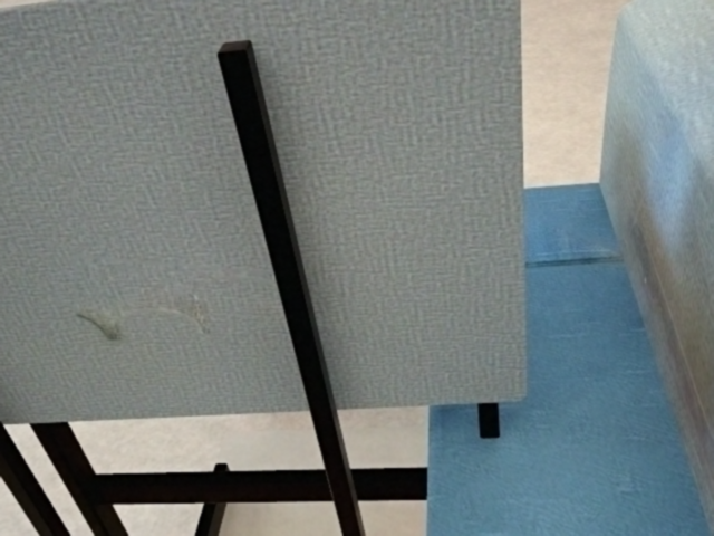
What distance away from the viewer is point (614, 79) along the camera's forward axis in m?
1.067

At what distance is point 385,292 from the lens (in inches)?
26.80

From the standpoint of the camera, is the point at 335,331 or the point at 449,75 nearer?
the point at 449,75

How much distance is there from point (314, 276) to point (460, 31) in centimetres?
24.9

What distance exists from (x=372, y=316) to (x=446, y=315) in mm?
68

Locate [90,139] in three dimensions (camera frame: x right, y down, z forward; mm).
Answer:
(-213, -103, 609)

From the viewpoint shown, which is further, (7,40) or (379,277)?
(379,277)

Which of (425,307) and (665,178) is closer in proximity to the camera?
(425,307)

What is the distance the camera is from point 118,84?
0.579m

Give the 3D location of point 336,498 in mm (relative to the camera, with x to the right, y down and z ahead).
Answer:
(-23, 251, 830)

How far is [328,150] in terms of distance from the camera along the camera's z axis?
59.9 centimetres

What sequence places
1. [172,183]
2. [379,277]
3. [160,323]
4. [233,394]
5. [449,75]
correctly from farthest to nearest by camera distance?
[233,394] > [160,323] > [379,277] > [172,183] > [449,75]

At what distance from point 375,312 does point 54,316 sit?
309mm

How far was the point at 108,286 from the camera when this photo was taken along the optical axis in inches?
27.60

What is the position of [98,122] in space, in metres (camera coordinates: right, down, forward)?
(-0.204, -0.115, 0.600)

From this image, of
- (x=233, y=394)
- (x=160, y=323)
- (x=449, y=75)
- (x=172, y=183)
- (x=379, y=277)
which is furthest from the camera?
(x=233, y=394)

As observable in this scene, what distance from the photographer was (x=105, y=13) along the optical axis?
54.7 cm

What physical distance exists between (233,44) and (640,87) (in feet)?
1.895

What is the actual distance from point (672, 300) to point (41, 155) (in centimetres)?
63.1

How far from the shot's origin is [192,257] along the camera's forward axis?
26.51 inches

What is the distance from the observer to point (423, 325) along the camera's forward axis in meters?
0.701

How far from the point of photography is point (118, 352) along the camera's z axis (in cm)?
75.1

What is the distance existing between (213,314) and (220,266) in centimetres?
5.8
